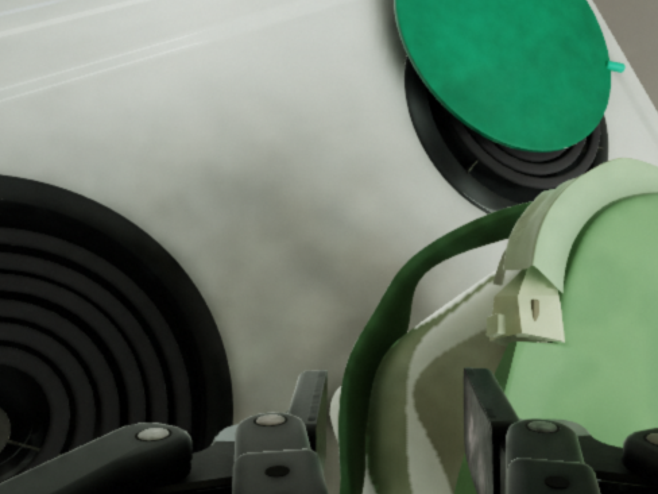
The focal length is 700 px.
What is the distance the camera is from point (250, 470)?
0.092 m

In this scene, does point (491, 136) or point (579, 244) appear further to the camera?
point (491, 136)

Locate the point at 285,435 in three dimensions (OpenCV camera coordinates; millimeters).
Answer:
(-7, 31, 114)

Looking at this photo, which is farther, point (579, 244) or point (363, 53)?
point (363, 53)

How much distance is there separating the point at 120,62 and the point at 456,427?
29.6 cm

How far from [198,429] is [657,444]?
12.40 inches

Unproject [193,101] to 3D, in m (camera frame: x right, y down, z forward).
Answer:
(-0.083, -0.089, 0.439)

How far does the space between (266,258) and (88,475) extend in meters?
0.328

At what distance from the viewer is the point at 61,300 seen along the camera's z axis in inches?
14.54

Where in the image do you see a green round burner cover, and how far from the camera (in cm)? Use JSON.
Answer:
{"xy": [502, 64], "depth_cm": 51.3}

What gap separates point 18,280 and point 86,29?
155 mm

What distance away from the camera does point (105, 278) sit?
38.2 centimetres

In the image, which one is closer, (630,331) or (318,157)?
(630,331)

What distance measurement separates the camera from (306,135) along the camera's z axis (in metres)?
0.464

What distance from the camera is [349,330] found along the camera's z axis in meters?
0.436

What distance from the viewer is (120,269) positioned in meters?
0.400

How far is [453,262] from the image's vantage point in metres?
0.481

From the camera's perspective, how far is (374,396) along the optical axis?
0.345 meters
